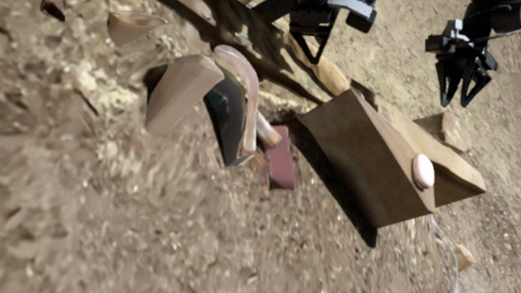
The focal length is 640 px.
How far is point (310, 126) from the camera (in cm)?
111.1
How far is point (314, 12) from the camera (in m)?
1.00
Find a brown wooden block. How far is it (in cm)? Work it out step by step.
Location: (390, 197)
Edge pixels: (342, 181), (404, 138)
Size in the image = √((404 − 342)² + (181 − 138)²) = 75 px
Physical size ≈ 13.7 cm
Depth = focal length × physical size / size in the image = 640 × 13.7 / 75 = 116.9 cm
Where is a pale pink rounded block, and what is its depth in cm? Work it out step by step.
Location: (427, 181)
Edge pixels: (423, 154), (423, 188)
Size in the image = 188 − 154 = 34 px
Physical size ≈ 6.1 cm
Depth = focal length × physical size / size in the image = 640 × 6.1 / 34 = 114.8 cm
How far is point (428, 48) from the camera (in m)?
1.14
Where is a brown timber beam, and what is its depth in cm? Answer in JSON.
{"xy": [213, 10], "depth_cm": 95.9}
